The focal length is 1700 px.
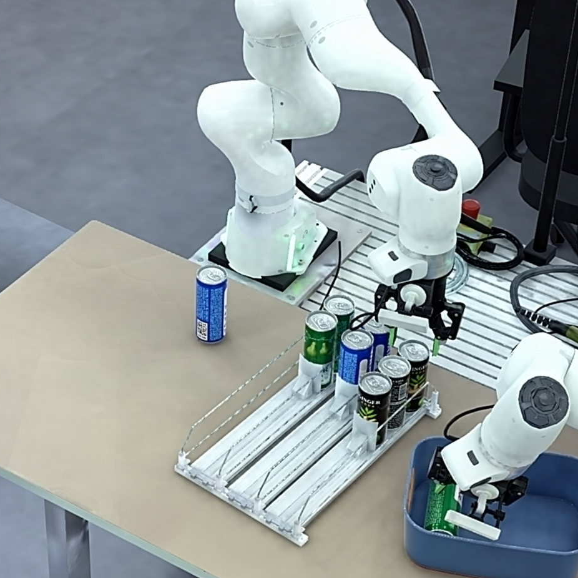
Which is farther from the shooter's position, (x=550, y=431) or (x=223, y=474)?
(x=223, y=474)

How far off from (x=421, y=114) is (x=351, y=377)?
0.435 meters

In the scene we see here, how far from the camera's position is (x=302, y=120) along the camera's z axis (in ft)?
9.918

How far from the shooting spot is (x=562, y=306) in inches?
127.04

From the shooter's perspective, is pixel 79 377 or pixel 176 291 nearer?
pixel 79 377

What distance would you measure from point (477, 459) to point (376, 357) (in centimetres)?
46.7

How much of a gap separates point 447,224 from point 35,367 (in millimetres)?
767

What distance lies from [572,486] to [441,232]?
0.456m

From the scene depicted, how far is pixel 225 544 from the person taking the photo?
2540 millimetres

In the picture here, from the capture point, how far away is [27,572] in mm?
3650

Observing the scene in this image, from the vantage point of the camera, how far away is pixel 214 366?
2.849 metres

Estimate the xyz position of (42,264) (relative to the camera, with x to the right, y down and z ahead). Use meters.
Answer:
(-0.441, -0.043, 3.038)

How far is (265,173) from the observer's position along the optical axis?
3085mm

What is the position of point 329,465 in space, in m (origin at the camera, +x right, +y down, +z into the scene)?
(0.064, 0.277, 2.666)

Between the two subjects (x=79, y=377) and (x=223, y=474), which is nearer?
(x=223, y=474)

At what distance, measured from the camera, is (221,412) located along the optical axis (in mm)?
2762

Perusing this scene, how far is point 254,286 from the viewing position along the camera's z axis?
3.216 metres

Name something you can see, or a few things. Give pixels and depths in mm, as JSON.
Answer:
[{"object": "green beverage can", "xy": [326, 331], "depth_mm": 2715}, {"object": "blue can", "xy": [362, 342], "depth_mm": 2697}, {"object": "black can", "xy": [374, 401], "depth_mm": 2634}]
